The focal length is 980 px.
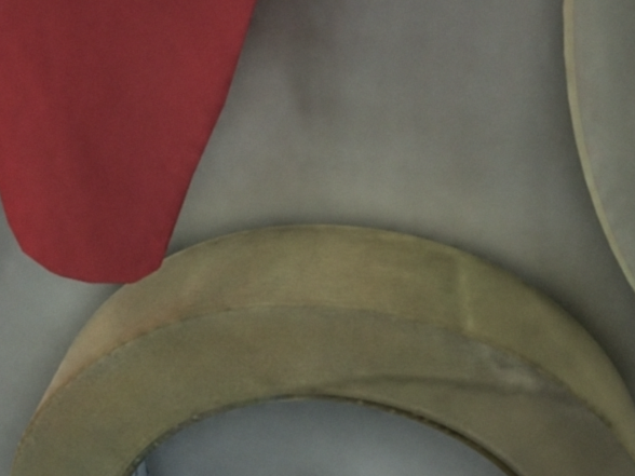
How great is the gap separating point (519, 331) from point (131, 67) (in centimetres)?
7.3

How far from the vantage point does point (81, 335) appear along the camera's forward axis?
17.4 centimetres

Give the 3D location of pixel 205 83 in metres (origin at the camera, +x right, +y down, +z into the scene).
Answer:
(-0.013, -0.018, 0.113)

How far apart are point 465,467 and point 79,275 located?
0.096m

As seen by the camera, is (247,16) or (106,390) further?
(106,390)

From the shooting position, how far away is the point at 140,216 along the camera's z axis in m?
0.120

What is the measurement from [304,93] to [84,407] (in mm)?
62

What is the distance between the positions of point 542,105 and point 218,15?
0.059 m

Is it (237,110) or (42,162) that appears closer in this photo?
(42,162)

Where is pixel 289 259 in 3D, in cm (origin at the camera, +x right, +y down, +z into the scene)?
(-0.4, 0.3, 15.4)

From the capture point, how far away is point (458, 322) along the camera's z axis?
145mm

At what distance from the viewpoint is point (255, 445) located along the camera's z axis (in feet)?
0.628

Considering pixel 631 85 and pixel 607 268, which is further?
pixel 607 268

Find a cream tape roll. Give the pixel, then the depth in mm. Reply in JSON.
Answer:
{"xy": [576, 423], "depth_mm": 150}

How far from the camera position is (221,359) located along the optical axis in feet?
0.495

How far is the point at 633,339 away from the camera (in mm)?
169

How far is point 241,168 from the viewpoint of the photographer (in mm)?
160

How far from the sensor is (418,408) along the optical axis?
5.97 inches
